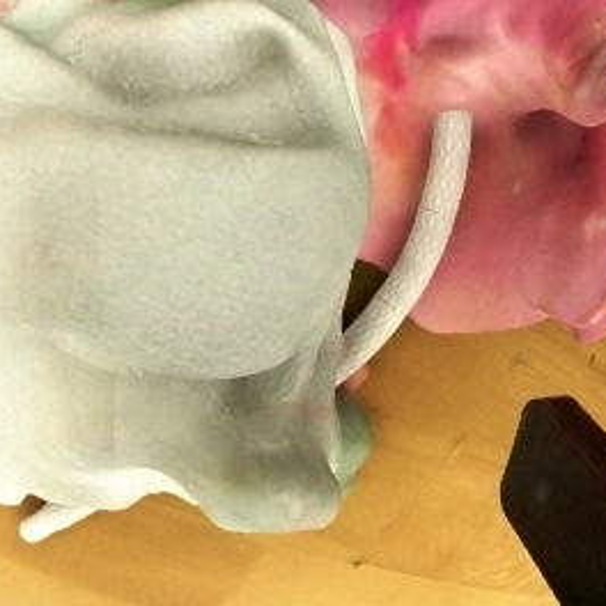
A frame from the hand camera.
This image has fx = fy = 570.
What is the range offset of the surface at <333, 508> behind the white cloth at <17, 157>? [mm] Leave out the unit.
45

dist the surface at <333, 508> to the white cloth at <17, 157>? [mm] Leave out the unit.
117

Please tell me whether the surface at <88, 58> or the surface at <340, 565> is farther from the camera.
surface at <340, 565>

Is the surface at <203, 391> located more distant from the camera compared to the surface at <161, 281>? Yes or no?
Yes.

How far is the surface at <88, 58> to the surface at <340, 565>? [mm] Leave out the unit.
245

